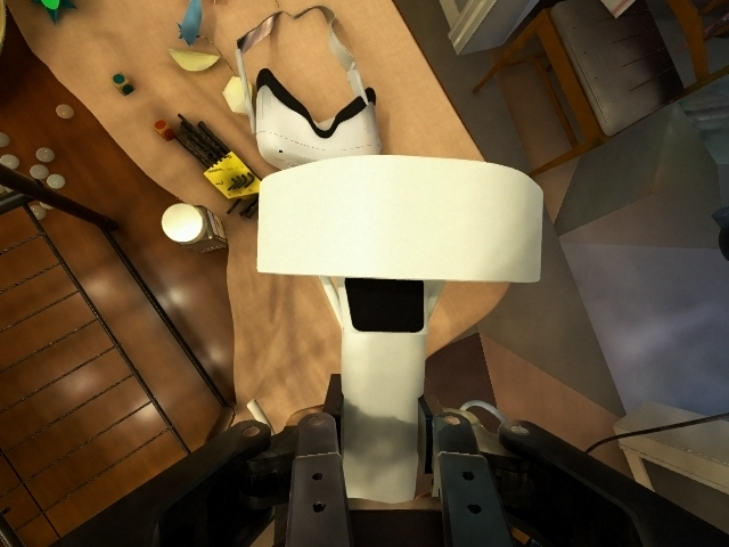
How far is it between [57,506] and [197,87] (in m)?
0.566

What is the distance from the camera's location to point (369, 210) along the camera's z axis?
0.072 m

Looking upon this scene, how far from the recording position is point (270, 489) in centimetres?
9.7

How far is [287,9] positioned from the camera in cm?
52.6

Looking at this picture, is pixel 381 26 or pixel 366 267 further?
pixel 381 26

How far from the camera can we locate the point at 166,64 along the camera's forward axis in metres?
0.471

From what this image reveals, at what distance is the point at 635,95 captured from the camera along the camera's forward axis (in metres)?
1.113

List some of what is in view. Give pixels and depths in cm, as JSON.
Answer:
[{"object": "vr headset", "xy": [285, 143], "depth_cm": 41.2}, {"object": "black metal rack", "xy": [24, 195], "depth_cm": 29.6}, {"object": "chair", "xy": [630, 78], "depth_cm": 111.3}, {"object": "spice jar", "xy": [175, 218], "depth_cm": 36.2}]

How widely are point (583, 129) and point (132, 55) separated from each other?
1.306 meters

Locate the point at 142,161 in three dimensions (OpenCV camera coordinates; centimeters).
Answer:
(-30.3, -15.3, 45.6)

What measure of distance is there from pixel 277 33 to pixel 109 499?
68.4 cm

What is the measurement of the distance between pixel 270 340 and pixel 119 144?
33.5 centimetres

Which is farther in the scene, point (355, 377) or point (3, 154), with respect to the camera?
point (3, 154)

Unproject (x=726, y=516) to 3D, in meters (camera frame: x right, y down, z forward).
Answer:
(1.340, 0.901, 1.237)

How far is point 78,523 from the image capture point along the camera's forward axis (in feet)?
1.324

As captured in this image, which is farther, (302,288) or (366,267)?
(302,288)

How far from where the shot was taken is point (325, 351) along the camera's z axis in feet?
1.582

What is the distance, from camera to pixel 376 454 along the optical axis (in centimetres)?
12.2
